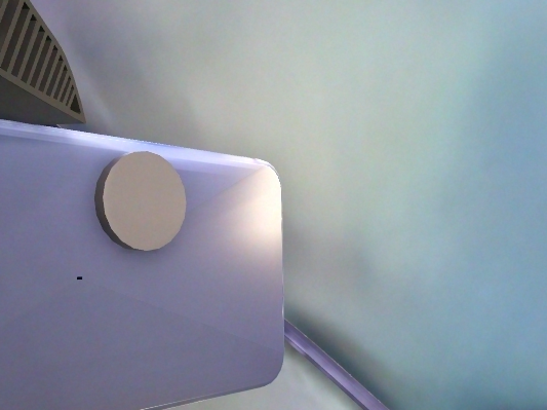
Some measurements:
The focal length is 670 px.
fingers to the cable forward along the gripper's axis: 4 in
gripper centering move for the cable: 2 in right / 1 in down
